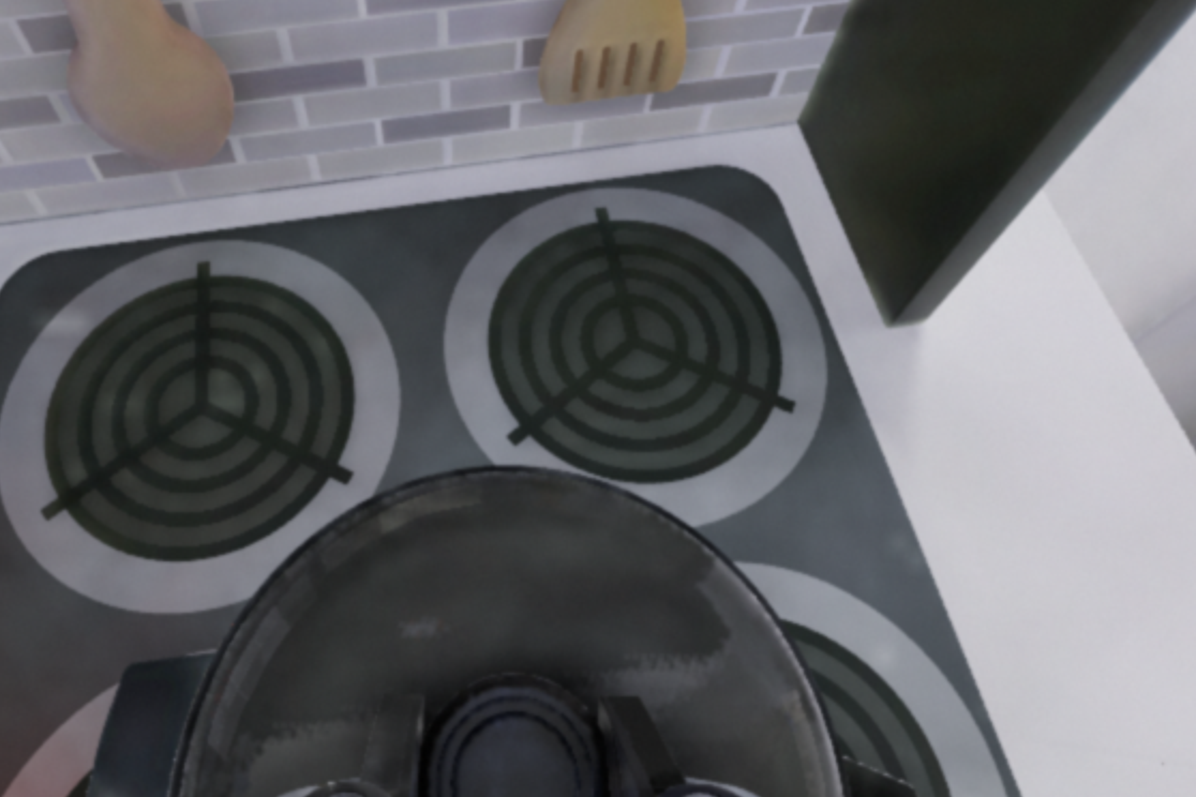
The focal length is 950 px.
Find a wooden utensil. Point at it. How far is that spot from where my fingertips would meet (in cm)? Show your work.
Where the fingertips would meet: pixel (513, 759), depth ≈ 15.5 cm
Wooden utensil: pixel (174, 76), depth ≈ 25.8 cm
Ahead = object depth - fingertip depth = 25.8 - 15.5 = 10.3 cm
Right of the fingertips ≈ -8.9 cm
Down from the fingertips ≈ -13.2 cm
Straight-line distance = √(ahead² + right² + down²) = √(10.3² + (-8.9)² + (-13.2)²) = 19.0 cm
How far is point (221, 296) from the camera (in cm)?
30.0
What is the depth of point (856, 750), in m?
0.234
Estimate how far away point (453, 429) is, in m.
0.277
